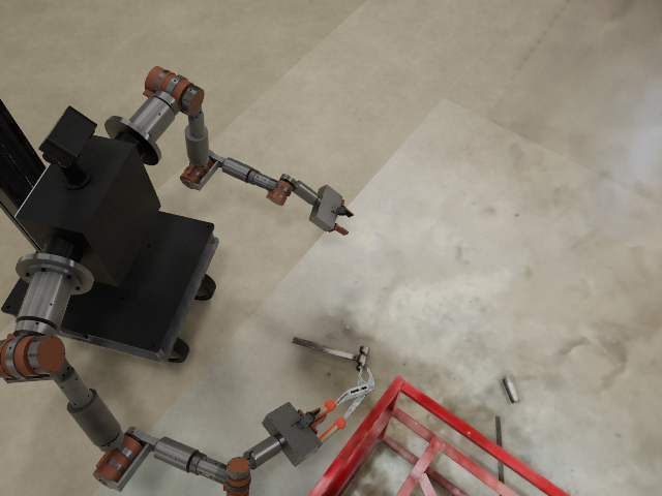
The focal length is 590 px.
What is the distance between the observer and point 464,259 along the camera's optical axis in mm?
2316

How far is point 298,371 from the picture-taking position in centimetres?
208.6

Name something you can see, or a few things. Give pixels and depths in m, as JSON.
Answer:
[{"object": "red handled pliers", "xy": [363, 386], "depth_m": 1.633}, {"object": "hammer", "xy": [364, 353], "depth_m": 2.087}]

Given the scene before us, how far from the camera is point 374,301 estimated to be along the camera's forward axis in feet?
7.303

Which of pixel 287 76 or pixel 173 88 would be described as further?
pixel 287 76

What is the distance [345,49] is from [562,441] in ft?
6.682

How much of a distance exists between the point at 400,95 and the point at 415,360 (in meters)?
1.308

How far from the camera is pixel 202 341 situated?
2147 mm

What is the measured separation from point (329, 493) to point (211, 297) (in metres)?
0.884

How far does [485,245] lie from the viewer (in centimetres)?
235.0

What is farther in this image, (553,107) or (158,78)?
(553,107)

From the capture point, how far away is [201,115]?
179.8 centimetres

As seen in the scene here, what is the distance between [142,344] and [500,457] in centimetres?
103.6

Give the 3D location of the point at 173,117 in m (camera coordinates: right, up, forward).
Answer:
(-0.455, 0.377, 1.699)

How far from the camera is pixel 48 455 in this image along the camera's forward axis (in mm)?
1944

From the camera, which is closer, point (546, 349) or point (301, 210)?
point (546, 349)

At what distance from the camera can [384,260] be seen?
2316 mm

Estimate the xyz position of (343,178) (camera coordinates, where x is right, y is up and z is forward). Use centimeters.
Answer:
(5.5, 29.9, 252.9)
